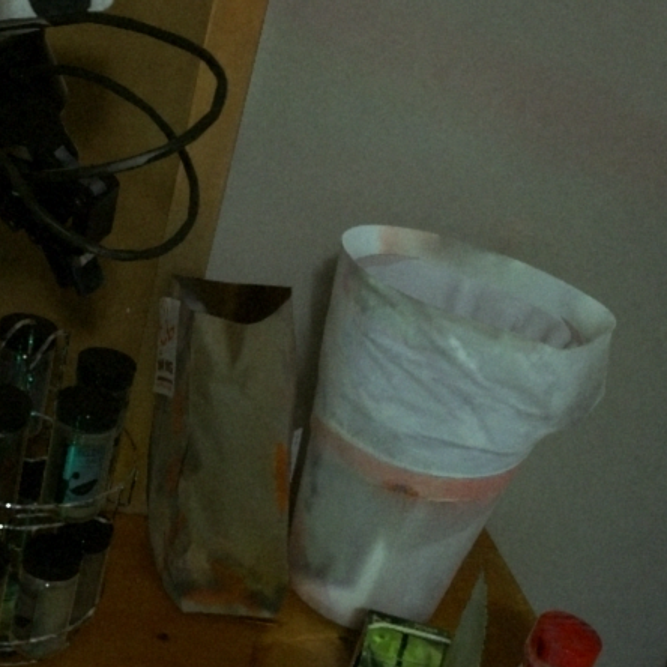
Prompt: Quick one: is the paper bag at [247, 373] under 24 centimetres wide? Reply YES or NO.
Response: YES

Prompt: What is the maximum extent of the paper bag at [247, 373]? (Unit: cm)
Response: 29.5 centimetres

